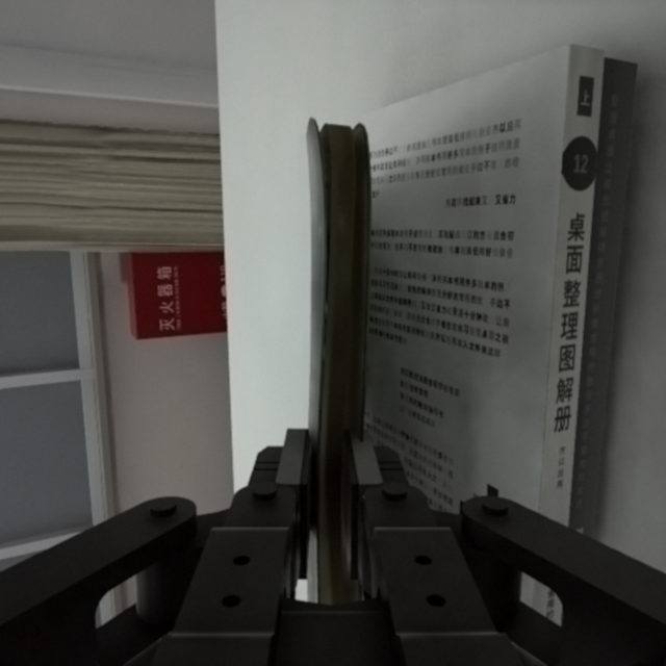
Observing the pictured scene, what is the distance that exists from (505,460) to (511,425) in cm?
1.3

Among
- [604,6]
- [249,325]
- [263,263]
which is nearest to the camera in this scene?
[604,6]

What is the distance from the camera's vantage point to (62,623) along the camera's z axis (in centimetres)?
8.4

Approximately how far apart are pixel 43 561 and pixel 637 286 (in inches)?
7.70

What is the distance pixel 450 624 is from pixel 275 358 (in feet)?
1.53

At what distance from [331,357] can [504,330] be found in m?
0.08

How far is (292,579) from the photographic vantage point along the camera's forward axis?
0.370 feet

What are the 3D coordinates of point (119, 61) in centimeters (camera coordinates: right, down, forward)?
(-57.4, -72.8, 154.7)

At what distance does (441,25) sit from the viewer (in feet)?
0.93

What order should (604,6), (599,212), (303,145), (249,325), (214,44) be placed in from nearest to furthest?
(599,212), (604,6), (303,145), (249,325), (214,44)

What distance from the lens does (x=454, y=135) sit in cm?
20.2

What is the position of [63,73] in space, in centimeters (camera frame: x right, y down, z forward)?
(-69.8, -67.3, 149.5)

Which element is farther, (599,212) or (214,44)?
(214,44)

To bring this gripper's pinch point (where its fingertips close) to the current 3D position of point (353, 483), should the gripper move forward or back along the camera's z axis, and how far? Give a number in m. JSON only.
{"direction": "back", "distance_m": 0.031}

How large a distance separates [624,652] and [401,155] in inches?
7.49

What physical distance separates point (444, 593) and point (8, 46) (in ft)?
5.75

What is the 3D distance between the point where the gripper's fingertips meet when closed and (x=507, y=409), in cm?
7.2

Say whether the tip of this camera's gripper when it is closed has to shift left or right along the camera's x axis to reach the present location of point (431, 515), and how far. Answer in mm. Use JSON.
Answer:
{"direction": "right", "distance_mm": 19}

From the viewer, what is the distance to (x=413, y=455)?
0.24m

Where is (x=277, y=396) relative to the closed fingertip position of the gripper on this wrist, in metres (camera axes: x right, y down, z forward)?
(-0.050, 0.023, 0.384)

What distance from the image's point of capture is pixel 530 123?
171 mm

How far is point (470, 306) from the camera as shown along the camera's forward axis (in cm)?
20.2

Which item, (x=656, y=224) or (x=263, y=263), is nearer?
(x=656, y=224)

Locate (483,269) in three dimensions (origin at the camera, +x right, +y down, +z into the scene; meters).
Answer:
(0.051, -0.022, 0.195)

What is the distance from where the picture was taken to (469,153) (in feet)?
0.64

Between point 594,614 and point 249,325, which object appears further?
point 249,325

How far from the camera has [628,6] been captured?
0.644 feet
